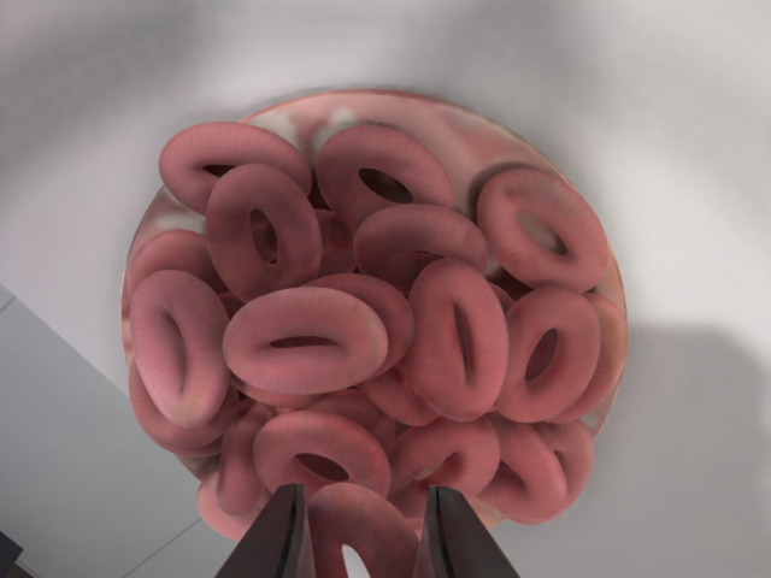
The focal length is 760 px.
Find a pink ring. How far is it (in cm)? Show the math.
Location: (299, 267)
Edges: (207, 246), (314, 211)
Size in the image = √((314 − 207)² + (246 − 211)²) = 113 px
Physical size ≈ 1.9 cm
Distance = focal length × physical size ÷ size in the image = 760 × 1.9 ÷ 113 = 12.8 cm
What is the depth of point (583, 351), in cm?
13.1
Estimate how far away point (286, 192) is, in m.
0.125
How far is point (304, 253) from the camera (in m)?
0.128
